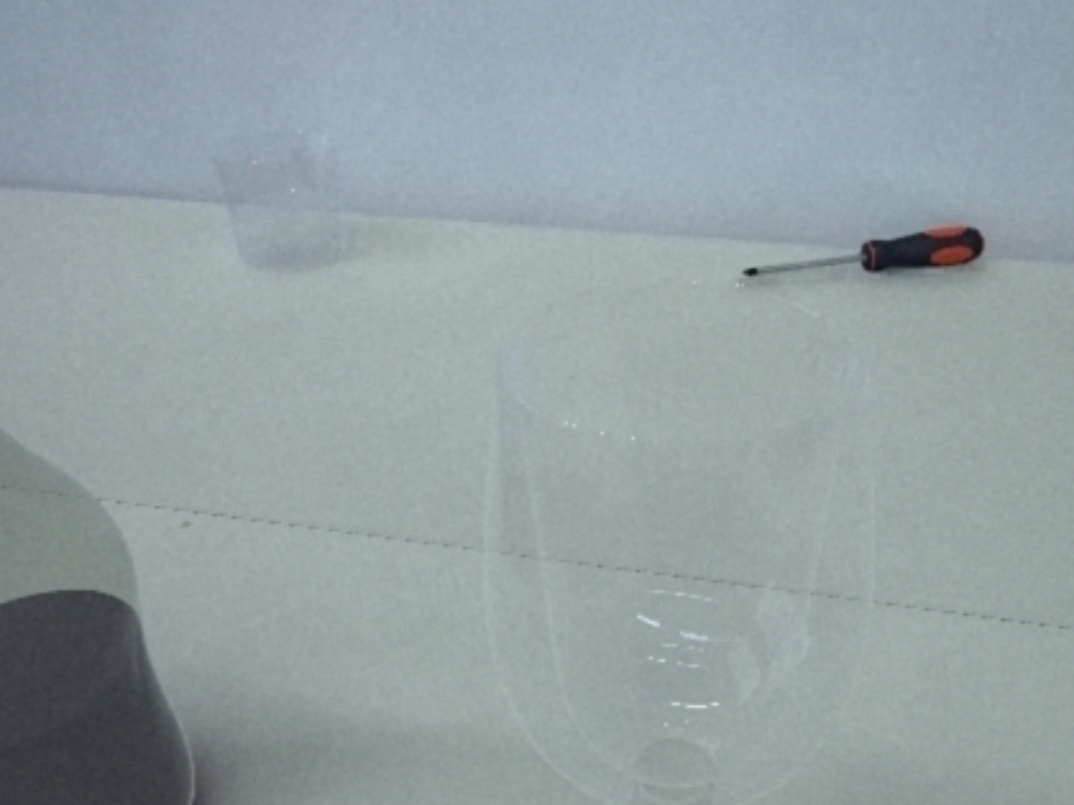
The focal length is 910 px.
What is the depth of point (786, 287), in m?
0.620
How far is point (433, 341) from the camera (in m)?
0.542
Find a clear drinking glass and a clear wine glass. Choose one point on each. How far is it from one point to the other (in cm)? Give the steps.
Clear drinking glass: at (285, 182), depth ≈ 60.6 cm
Clear wine glass: at (671, 425), depth ≈ 17.7 cm
Offset in the image plane ≈ 29.2 cm
Depth offset = 60.6 − 17.7 = 42.9 cm
Distance = √(offset in the image plane² + depth offset²) = √(29.2² + 42.9²) = 51.9 cm
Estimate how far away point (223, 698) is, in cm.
30.4
